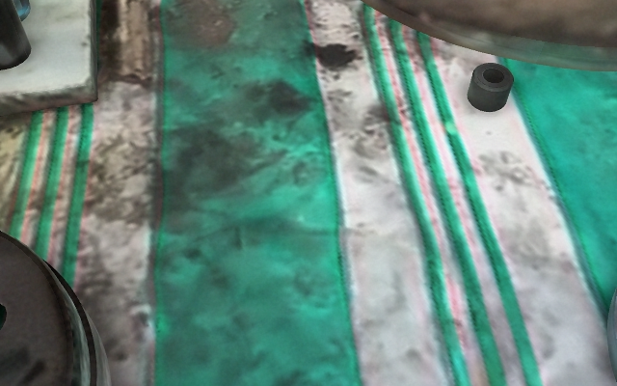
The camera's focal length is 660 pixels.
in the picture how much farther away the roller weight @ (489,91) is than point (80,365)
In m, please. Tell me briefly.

My estimate is 0.094 m.

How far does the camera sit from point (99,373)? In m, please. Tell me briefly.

Roughly 0.219 m from the viewpoint.

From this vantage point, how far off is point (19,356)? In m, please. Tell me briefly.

Roughly 0.202 m.

